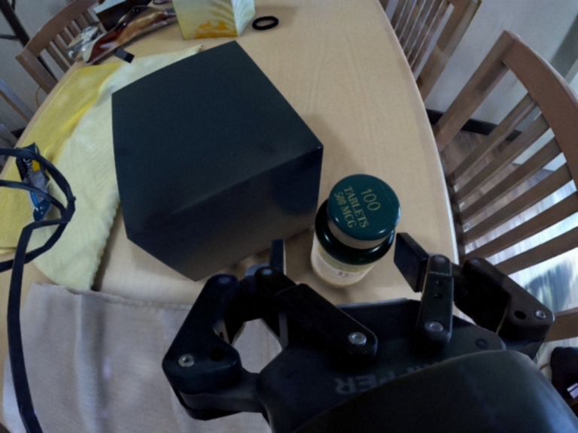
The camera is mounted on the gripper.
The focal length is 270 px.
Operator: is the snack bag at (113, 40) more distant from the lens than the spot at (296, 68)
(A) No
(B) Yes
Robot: B
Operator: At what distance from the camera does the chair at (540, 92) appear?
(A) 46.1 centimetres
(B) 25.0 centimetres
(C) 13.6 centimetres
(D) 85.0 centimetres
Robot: B
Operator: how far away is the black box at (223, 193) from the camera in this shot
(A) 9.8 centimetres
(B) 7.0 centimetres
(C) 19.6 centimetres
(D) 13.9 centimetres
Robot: D
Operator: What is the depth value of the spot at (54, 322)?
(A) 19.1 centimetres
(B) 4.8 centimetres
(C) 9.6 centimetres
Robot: A
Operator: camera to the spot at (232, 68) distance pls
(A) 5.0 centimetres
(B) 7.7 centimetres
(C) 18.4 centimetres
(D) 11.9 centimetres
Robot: C
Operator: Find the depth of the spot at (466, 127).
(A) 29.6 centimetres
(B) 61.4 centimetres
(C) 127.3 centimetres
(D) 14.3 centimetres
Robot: C
